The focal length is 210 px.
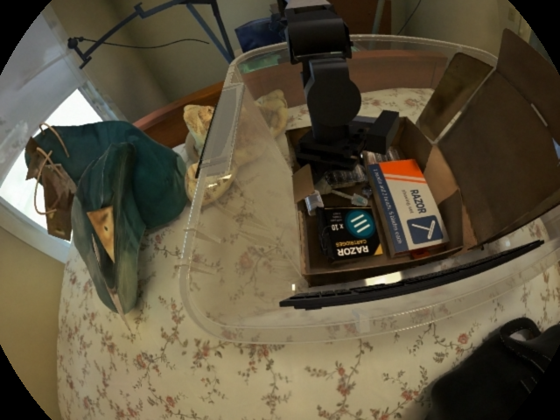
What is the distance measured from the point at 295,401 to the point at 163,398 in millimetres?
271

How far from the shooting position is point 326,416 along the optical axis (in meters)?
0.22

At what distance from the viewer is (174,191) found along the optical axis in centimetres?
42.0

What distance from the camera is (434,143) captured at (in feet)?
1.38

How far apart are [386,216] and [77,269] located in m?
0.93

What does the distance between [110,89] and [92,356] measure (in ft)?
5.42

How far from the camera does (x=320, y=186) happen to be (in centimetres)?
39.8

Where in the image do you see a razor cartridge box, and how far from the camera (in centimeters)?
[356, 231], 34.0 centimeters

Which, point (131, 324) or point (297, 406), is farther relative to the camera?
point (131, 324)

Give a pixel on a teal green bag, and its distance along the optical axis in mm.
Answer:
[86, 176], 244 mm

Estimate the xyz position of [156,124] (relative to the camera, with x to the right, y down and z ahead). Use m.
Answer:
(-0.398, -0.274, 0.570)

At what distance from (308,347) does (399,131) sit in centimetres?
46.2

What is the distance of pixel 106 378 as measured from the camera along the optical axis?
0.28 meters

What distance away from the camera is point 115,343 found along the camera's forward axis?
337 mm

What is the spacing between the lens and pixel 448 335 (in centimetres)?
23.6

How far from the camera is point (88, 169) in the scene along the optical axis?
0.25 metres

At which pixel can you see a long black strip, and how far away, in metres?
(453,276), 0.186 metres

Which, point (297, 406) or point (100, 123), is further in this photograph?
point (100, 123)

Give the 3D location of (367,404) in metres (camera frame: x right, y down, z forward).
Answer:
(0.139, 0.308, 0.217)

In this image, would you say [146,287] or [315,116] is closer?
[315,116]
